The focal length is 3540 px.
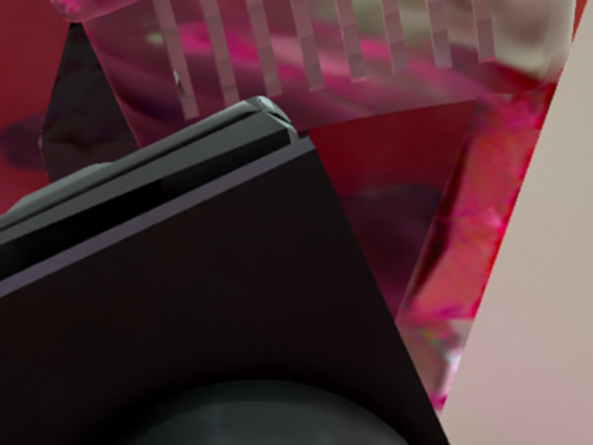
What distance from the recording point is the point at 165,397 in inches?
18.29

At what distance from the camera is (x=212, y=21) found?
2.648ft

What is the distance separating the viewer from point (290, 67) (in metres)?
0.810

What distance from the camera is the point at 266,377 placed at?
466 millimetres

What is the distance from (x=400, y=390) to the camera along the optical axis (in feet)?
1.542

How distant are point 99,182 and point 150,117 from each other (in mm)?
343

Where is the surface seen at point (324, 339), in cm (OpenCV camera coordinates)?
(0.4, 1.5, 46.6)

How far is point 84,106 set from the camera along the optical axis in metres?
0.862

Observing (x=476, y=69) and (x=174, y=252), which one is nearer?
(x=174, y=252)

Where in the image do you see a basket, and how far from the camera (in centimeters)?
(538, 23), 78.8 centimeters

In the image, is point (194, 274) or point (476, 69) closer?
point (194, 274)

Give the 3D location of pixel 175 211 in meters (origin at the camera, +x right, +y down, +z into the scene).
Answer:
(-0.016, -0.001, 0.458)

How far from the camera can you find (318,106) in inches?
32.28

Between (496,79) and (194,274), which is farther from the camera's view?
(496,79)

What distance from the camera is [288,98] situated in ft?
2.686

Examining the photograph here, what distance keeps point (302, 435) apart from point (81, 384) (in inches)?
1.30

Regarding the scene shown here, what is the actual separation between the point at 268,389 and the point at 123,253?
26 millimetres
